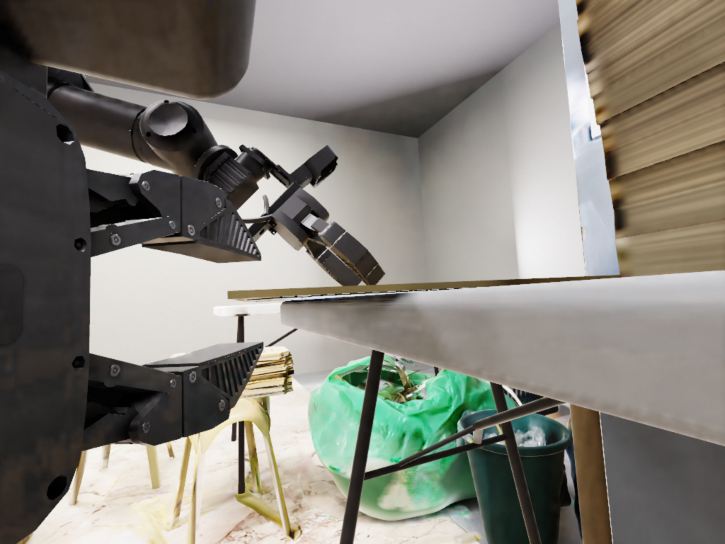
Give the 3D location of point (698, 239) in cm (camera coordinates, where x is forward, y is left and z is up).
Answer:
(13.2, -13.1, 1.3)

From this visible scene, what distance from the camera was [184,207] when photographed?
132 millimetres

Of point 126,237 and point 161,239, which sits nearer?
point 126,237

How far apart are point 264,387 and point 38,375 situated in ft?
3.66

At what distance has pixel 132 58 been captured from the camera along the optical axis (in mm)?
206

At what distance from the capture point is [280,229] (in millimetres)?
461

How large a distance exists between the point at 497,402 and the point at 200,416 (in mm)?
758

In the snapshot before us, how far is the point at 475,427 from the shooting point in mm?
584

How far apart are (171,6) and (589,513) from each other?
1064 mm

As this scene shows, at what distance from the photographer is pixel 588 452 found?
0.75 meters

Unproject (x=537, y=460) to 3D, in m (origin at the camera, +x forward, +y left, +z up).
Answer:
(0.881, -0.453, -0.489)

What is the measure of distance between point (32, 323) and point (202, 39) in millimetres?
197

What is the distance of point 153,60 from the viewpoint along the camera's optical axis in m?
0.21

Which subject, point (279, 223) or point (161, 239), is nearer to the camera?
point (161, 239)

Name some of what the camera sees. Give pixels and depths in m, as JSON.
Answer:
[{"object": "pale yellow stool", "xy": [249, 411], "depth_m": 1.068}]

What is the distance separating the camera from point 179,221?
12.9 centimetres

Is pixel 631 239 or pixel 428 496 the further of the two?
pixel 428 496

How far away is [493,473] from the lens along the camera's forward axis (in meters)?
0.92
